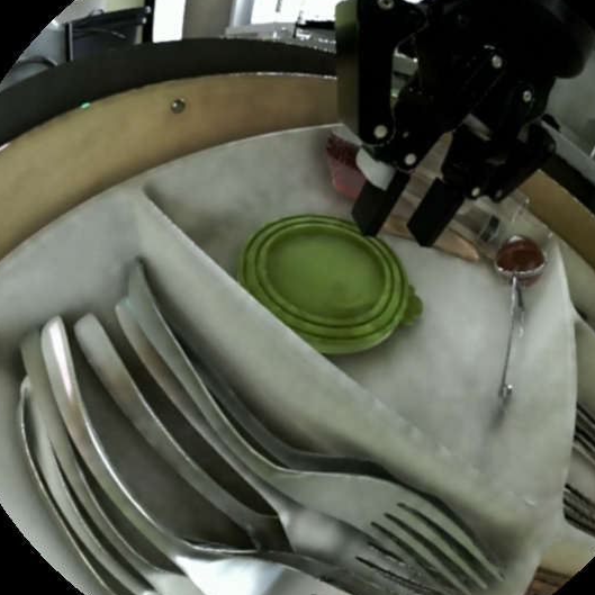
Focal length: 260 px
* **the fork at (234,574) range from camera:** 38 mm
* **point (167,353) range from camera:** 85 mm
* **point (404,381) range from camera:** 110 mm
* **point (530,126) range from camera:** 76 mm
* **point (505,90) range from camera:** 59 mm
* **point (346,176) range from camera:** 181 mm
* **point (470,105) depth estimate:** 63 mm
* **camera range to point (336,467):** 66 mm
